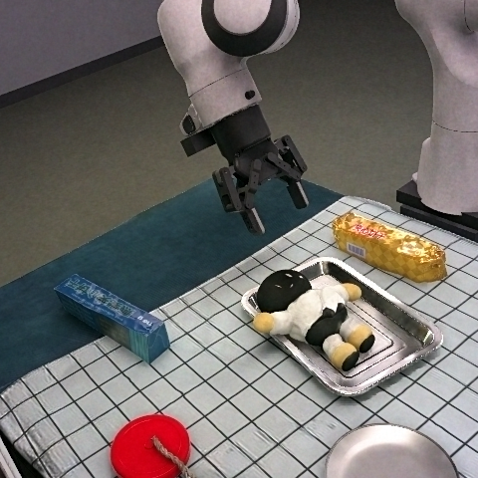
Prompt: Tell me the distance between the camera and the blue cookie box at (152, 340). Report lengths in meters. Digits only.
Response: 0.831

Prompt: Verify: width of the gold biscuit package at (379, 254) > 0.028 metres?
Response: yes

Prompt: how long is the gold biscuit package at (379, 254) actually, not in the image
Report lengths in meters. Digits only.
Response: 0.182

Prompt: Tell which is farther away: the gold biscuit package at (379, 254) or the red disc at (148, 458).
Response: gold biscuit package

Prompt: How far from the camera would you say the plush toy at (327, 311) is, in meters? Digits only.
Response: 0.793

